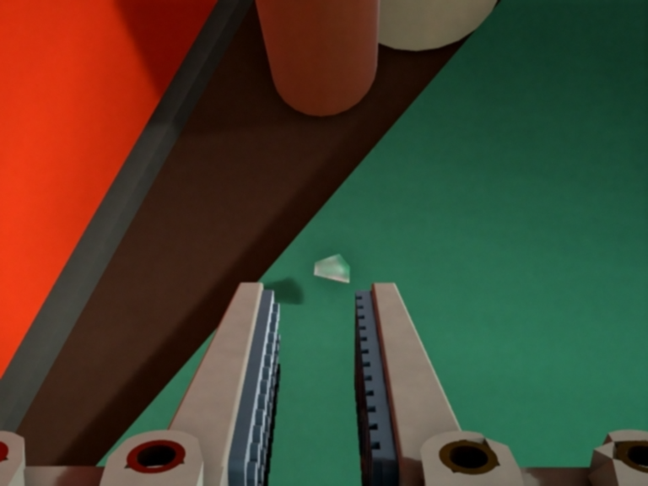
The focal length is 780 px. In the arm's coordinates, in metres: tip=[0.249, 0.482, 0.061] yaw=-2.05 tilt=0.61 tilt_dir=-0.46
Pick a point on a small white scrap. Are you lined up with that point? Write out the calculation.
Small white scrap: pixel (331, 271)
Spot straight below the gripper: (324, 390)
Error right in the image ≈ 0.002 m
Error up in the image ≈ 0.034 m
Image right, in the arm's axes = (cos(yaw), sin(yaw)) = (cos(-2.05), sin(-2.05)) = (-0.461, -0.887)
Image up, in the arm's axes = (-sin(yaw), cos(yaw)) = (0.887, -0.461)
Move = error right · image right + error up · image up = 0.002 · (-0.461, -0.887) + 0.034 · (0.887, -0.461) = (0.029, -0.017) m
Goal = tip + move = (0.249, 0.482) + (0.029, -0.017) = (0.278, 0.465) m
Distance to move = √(0.029² + (-0.017)²) = 0.034 m
Lined up (within 0.02 m)? 0.034 ≥ 0.02, so no
